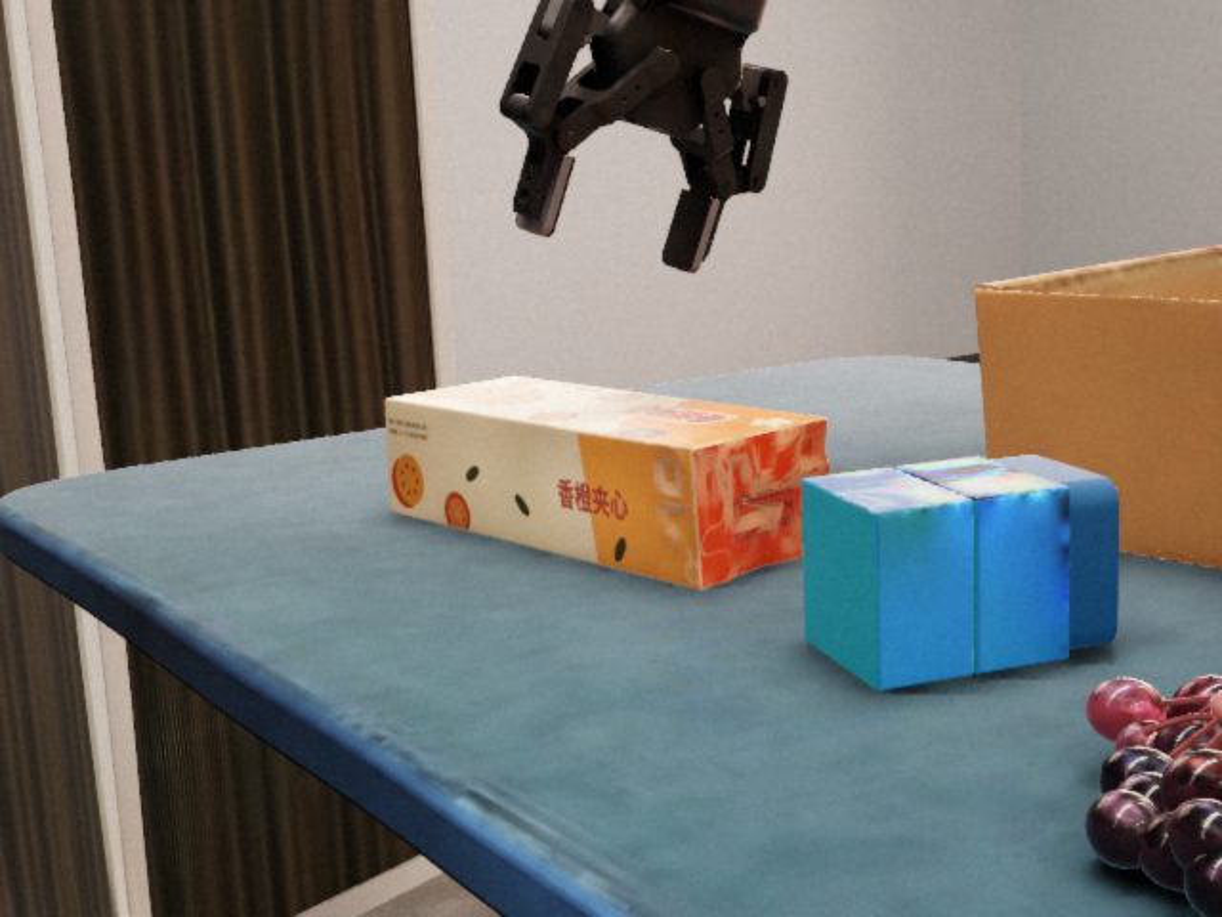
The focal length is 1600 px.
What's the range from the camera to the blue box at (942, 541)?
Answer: 53 cm
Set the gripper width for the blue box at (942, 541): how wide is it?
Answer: 11 cm
